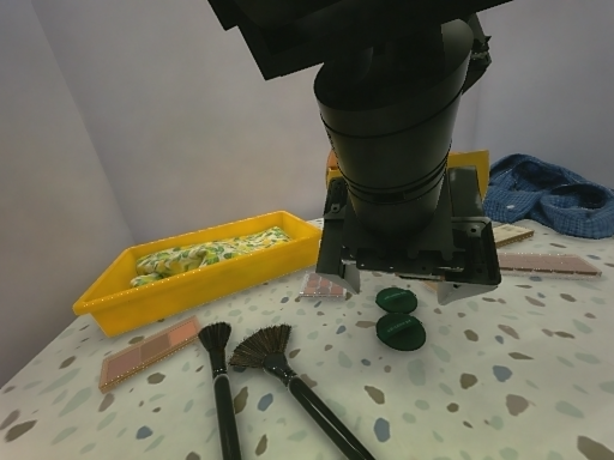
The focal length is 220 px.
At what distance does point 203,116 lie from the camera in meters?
0.582

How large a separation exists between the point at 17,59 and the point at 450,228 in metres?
0.736

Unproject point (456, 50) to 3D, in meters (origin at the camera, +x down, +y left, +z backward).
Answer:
(-0.059, -0.049, -0.072)

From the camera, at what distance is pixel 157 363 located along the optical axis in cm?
25.6

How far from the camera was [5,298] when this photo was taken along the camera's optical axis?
11.97 inches

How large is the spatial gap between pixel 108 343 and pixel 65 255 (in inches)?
9.17

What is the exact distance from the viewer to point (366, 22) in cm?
6.2

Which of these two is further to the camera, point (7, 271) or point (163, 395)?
point (7, 271)

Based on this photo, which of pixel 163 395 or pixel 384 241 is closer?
pixel 384 241

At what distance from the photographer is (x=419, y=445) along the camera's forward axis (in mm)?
156

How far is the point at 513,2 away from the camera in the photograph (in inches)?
24.60

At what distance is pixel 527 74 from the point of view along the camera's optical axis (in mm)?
630

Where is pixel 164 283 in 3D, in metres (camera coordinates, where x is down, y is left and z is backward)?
(0.075, 0.201, -0.308)

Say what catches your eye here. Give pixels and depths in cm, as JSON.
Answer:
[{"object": "green round powder puff", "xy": [389, 328], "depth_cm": 24.4}, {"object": "black makeup brush", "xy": [228, 425], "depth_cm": 17.2}, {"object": "fan shaped makeup brush", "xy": [275, 361], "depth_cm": 22.0}, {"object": "yellow tray", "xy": [146, 302], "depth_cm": 31.4}, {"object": "long clear palette", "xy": [539, 264], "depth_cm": 31.2}]

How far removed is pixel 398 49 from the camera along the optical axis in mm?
75

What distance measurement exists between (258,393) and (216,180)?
56.5cm

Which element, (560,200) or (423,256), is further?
(560,200)

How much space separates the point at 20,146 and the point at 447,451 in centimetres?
68.6
